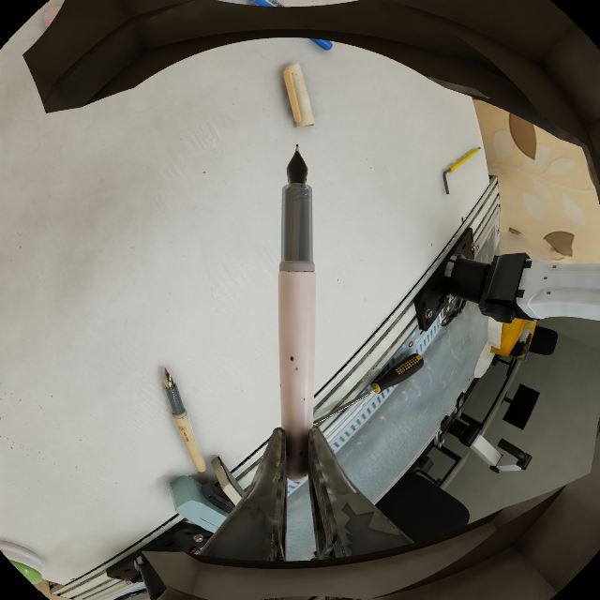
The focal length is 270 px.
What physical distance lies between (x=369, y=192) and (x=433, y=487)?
1.699 m

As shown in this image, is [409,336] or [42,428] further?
[409,336]

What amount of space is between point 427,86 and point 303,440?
16.05 inches

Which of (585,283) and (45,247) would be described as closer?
(45,247)

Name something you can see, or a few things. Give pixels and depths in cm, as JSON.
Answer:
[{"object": "beige pen", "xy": [194, 455], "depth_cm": 19.9}, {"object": "cream pen cap", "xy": [295, 92], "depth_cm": 15.9}, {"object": "pale pink pen", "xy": [290, 353], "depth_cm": 8.2}]

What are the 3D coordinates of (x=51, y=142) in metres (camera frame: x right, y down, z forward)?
(-0.148, -0.094, 0.090)

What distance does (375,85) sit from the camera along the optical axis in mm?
208

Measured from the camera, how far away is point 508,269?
0.268 metres

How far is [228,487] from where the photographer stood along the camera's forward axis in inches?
7.74

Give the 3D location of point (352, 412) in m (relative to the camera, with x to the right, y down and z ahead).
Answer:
(0.068, 0.147, 0.327)

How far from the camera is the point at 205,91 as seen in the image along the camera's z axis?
135 mm

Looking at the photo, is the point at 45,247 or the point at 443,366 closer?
the point at 45,247

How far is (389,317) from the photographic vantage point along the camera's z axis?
1.042 feet

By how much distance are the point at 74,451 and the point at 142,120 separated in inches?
10.00

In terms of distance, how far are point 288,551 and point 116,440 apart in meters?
0.513

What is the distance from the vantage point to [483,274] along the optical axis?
31.6cm

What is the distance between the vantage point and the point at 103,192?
0.123 meters

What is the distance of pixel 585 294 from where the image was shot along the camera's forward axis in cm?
15.3
